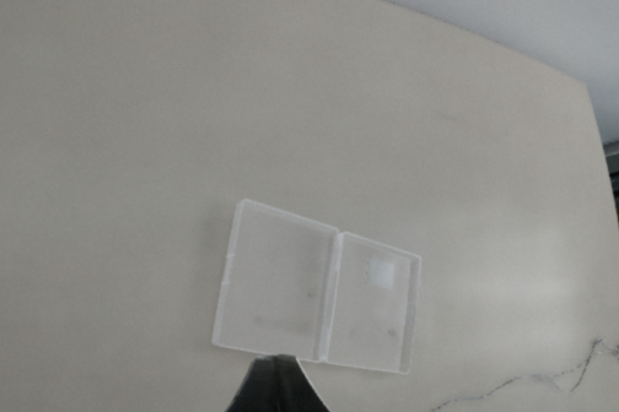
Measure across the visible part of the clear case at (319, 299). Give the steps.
Real span ≈ 11.1 cm
Edges: (309, 361), (333, 226)
Span in the image = √((333 - 309)² + (361 - 226)²) = 137 px
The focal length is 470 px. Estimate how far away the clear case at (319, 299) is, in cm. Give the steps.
Distance = focal length · real span / span in the image = 470 · 11.1 / 137 = 38.1 cm
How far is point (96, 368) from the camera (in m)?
0.288
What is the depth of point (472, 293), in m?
0.467
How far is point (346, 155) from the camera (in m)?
0.414
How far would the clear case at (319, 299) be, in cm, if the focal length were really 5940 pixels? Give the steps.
Distance = focal length · real span / span in the image = 5940 · 11.1 / 137 = 481.3 cm
